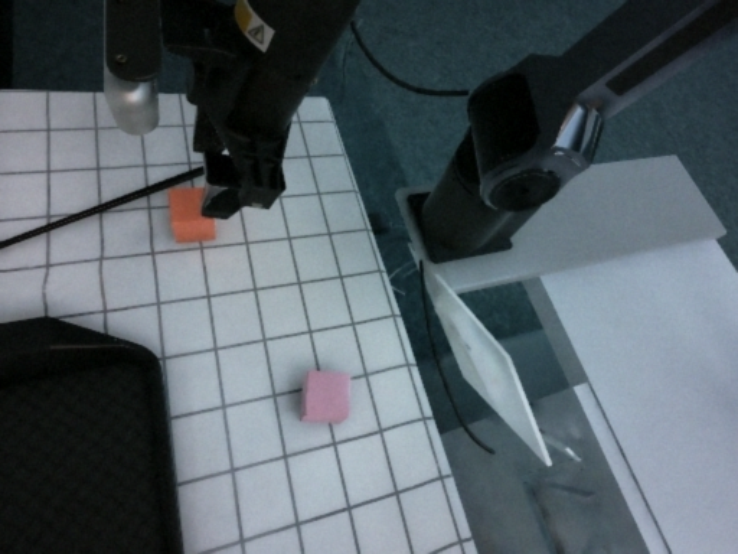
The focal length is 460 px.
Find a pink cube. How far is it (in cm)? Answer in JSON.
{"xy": [322, 397], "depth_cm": 35.0}
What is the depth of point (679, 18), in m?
0.25
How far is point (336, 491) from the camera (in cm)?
35.5
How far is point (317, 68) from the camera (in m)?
0.27
